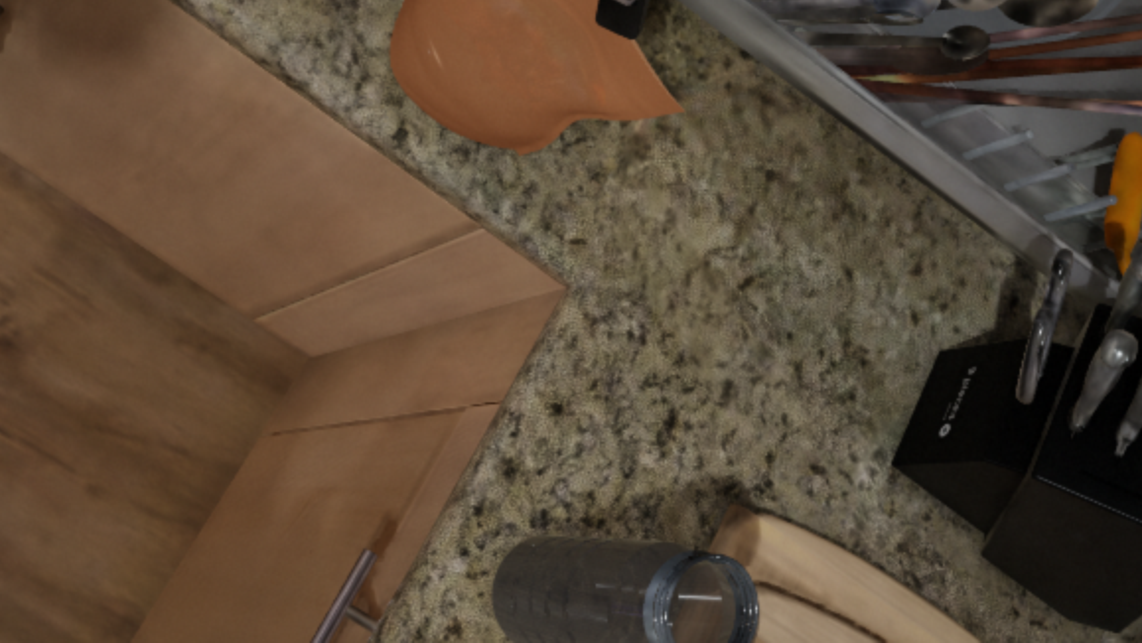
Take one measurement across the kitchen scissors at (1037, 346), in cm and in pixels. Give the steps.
True size ≈ 9.6 cm
Edges: (1022, 402), (1066, 248)
Size in pixels = √((1066 - 1022)² + (402 - 248)²) = 160 px
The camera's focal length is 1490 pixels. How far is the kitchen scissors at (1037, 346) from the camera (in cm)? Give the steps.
Depth = focal length · true size / size in pixels = 1490 · 9.6 / 160 = 89.4 cm
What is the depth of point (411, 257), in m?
1.179
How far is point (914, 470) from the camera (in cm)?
102.0
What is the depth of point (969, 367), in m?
1.024
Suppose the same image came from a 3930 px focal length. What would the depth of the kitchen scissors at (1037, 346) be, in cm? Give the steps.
Depth = focal length · true size / size in pixels = 3930 · 9.6 / 160 = 235.8 cm
